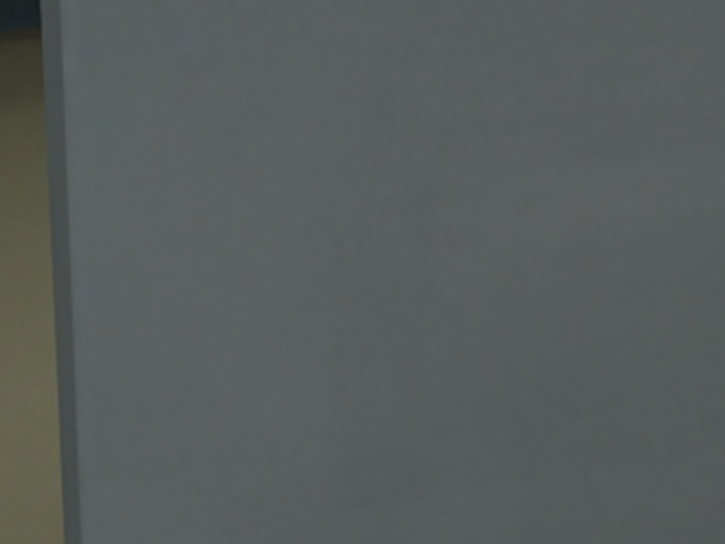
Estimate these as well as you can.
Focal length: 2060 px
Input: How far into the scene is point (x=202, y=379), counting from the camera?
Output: about 25.1 centimetres
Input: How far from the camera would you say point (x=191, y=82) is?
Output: about 22.9 centimetres
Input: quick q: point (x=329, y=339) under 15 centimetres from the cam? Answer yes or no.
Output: no
